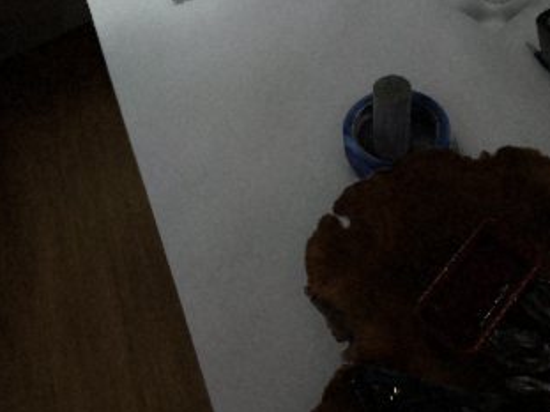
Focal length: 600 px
<question>Say how far the surface at (4, 161) is from the surface at (30, 0).</question>
<answer>~48.6 cm</answer>
<question>What is the Euclidean distance between the surface at (460, 85) and the surface at (381, 61)?</question>
<answer>~8.6 cm</answer>
<question>For the surface at (4, 161) and the surface at (460, 85), how much farther from the camera is the first?</question>
<answer>~103.3 cm</answer>
<question>Please tell me the depth of the surface at (381, 61) as seen from the camera.</question>
<answer>~62.5 cm</answer>
<question>Estimate the camera's range to the surface at (30, 0).</question>
<answer>~172.4 cm</answer>
